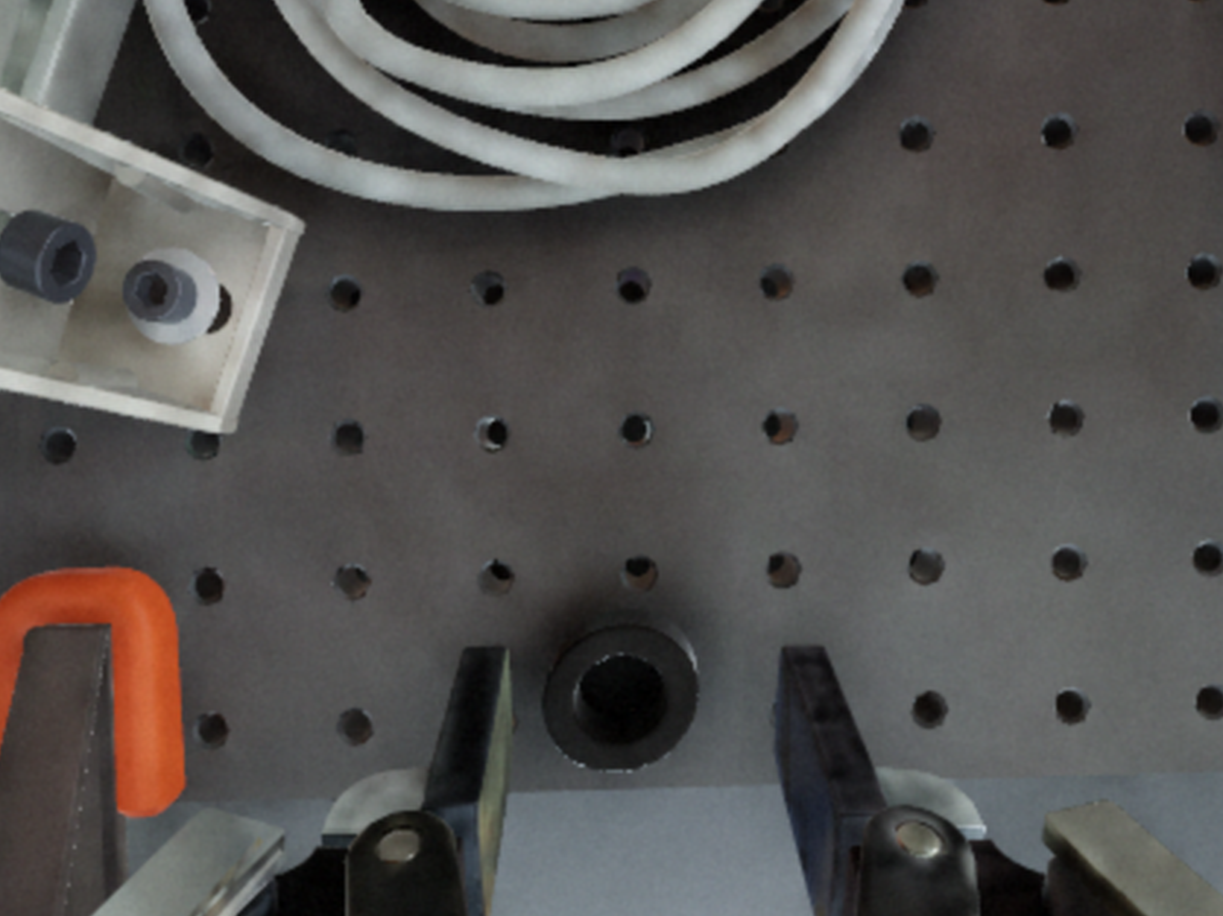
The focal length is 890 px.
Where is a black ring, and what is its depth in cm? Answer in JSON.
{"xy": [648, 642], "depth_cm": 14.6}
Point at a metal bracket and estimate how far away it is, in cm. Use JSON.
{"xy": [130, 273], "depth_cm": 14.2}
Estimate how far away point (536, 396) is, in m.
0.156
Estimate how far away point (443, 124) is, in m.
0.140
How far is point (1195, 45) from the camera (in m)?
0.157
